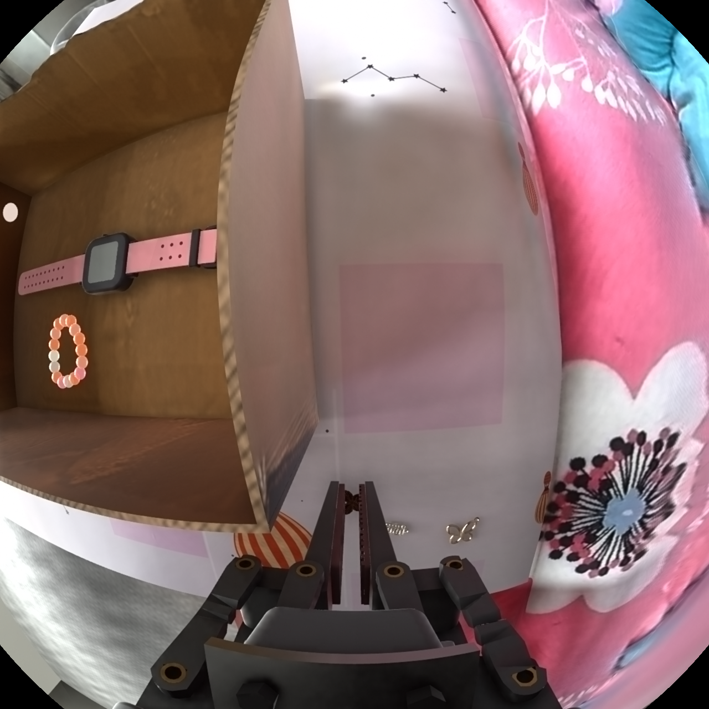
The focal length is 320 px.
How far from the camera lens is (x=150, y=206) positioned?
0.553 feet

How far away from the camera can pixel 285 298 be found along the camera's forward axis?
110 millimetres

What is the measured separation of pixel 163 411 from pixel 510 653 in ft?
0.677

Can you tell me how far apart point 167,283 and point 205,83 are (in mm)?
136

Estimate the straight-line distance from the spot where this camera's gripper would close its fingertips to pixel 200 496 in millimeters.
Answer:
99

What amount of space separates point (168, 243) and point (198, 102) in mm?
107

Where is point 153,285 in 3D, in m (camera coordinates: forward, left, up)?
(0.170, 0.128, 0.044)

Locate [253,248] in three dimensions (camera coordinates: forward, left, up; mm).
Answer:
(75, 26, 27)

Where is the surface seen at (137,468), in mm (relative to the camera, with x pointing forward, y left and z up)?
(94, 82, -43)

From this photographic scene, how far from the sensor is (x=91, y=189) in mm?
168

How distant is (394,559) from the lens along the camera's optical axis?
0.092 m

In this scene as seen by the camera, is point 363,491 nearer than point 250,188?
No

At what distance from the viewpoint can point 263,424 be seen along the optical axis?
72 millimetres

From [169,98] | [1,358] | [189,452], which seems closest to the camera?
[189,452]

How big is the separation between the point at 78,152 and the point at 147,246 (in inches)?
5.45

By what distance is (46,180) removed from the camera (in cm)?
15.8

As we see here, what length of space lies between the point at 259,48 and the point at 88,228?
20.7 cm

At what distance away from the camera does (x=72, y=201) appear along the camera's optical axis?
0.168 meters

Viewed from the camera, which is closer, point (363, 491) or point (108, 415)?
point (363, 491)

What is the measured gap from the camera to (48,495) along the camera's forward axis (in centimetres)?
6.2

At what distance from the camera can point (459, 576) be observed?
0.074 metres

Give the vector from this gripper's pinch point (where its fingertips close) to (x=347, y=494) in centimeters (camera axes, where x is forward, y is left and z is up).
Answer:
(0.1, 0.2, 0.5)

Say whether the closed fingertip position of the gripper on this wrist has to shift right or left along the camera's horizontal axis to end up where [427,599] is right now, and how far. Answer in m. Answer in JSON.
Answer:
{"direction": "right", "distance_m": 0.024}

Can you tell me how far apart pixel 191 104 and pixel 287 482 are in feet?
0.780

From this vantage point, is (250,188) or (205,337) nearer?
(250,188)

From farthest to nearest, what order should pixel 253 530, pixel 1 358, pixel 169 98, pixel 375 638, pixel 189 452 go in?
1. pixel 1 358
2. pixel 169 98
3. pixel 189 452
4. pixel 253 530
5. pixel 375 638
